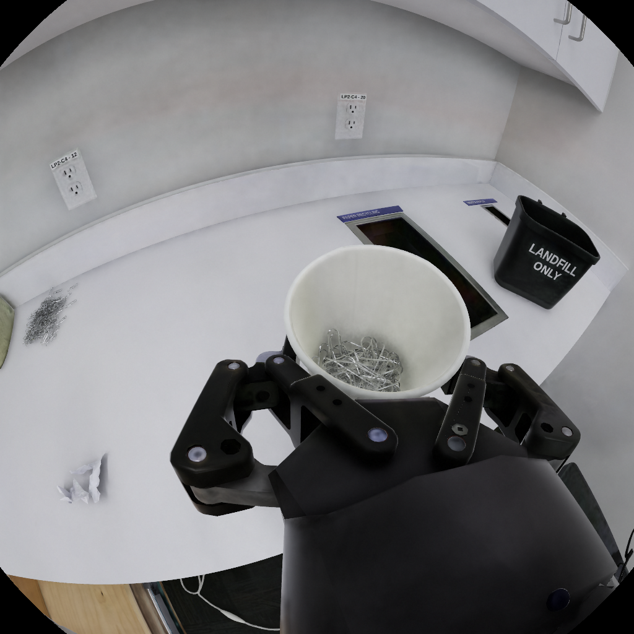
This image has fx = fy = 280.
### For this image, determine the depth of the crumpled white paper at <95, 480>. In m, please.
Approx. 0.222 m

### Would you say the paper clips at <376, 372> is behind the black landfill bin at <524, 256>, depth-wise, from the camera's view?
No

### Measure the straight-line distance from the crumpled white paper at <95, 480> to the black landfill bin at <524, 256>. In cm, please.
Approx. 73.6 cm

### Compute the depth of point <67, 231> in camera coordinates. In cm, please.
Approx. 40.5 cm

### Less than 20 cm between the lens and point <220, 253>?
No

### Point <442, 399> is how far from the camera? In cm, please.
Approx. 33.6 cm

